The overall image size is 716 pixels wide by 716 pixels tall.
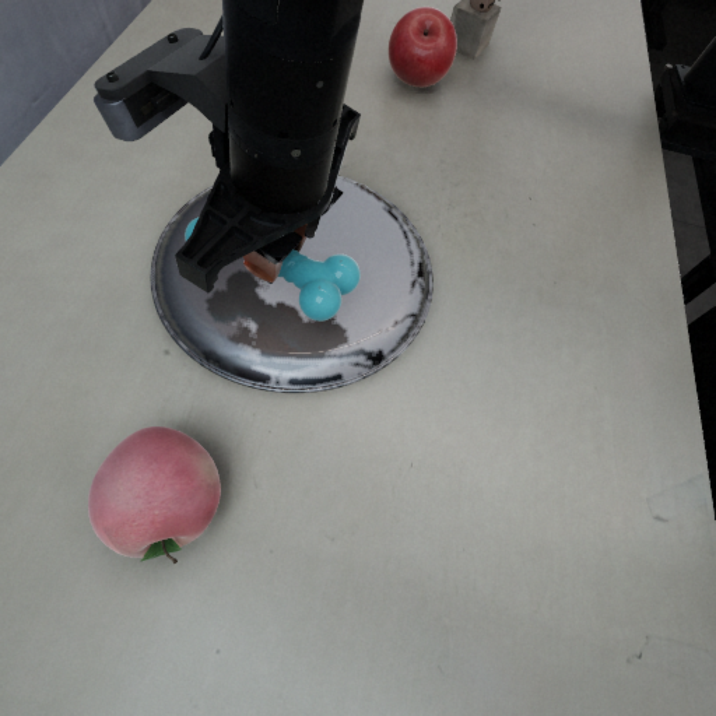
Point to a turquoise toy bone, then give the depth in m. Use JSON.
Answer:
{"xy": [295, 267], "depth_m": 0.334}

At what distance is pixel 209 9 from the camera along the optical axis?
0.61 m

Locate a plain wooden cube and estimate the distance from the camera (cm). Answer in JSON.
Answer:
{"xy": [477, 37], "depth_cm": 60.3}

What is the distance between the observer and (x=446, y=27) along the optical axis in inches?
20.60

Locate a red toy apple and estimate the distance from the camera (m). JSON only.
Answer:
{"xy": [420, 41], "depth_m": 0.522}

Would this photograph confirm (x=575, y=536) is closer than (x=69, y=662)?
No

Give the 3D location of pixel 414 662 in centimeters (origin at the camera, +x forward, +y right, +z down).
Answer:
(29.5, 3.6, 19.6)

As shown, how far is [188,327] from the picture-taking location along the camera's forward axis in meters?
0.37

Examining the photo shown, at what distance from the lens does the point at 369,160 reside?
511 mm

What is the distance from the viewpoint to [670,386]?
0.42 meters

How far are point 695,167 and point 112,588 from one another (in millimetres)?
846

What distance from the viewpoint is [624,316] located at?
0.45 metres

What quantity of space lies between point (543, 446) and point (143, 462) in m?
0.30

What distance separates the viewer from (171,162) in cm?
47.5

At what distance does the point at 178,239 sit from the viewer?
40.7cm

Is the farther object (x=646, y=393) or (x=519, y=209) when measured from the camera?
(x=519, y=209)

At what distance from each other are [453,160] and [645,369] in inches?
11.91

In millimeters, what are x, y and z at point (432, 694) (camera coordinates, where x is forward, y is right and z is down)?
(288, 47, 211)

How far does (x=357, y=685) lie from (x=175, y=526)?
5.97 inches

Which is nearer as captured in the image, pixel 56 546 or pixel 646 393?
pixel 56 546
